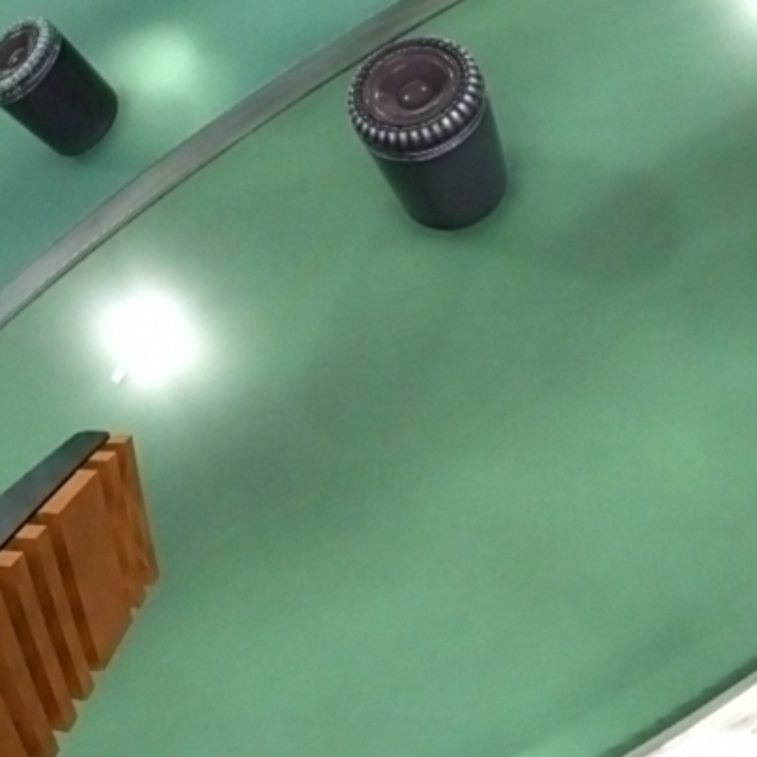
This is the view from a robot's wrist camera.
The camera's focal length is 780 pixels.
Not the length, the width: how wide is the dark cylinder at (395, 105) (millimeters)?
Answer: 59
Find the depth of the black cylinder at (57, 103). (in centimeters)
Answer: 41.2
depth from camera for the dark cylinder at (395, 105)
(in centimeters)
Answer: 32.1
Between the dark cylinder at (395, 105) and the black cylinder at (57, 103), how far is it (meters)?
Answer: 0.250
